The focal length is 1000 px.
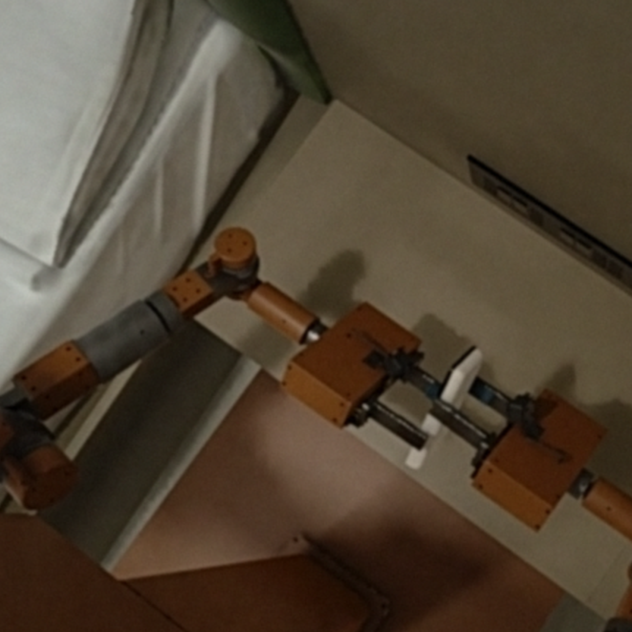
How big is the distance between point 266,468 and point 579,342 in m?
0.501

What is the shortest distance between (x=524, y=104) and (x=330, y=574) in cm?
76.3

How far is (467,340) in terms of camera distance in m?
1.368

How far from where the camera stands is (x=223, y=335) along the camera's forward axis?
1.448 metres

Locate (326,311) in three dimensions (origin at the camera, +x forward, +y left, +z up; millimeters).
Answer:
(1421, -18, 5)

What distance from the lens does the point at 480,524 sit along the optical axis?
1.314 meters

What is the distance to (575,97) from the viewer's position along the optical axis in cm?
86.8

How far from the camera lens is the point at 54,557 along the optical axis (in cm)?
75.6

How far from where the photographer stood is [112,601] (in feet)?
2.436

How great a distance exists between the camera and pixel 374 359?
1148 mm

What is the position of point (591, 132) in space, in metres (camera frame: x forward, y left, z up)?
(0.913, -0.259, 0.172)

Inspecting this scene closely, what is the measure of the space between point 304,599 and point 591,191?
22.88 inches

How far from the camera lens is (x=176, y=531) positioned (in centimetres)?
150.8

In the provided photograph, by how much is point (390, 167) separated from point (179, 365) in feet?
1.508
